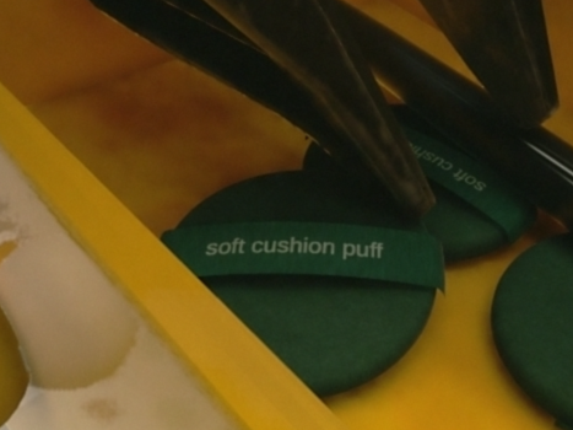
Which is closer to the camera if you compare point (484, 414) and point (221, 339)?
point (221, 339)

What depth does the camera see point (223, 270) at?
156 millimetres

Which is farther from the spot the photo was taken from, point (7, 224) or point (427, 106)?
point (427, 106)

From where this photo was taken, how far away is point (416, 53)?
202 millimetres

